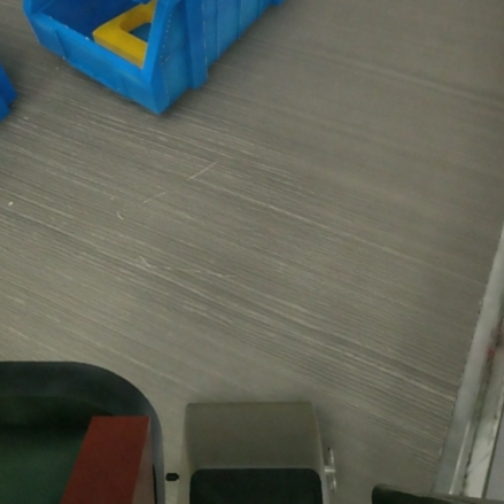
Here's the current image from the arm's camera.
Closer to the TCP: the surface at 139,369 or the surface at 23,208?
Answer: the surface at 139,369
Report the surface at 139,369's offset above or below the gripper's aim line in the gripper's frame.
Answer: down by 105 mm
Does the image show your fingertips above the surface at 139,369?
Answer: no
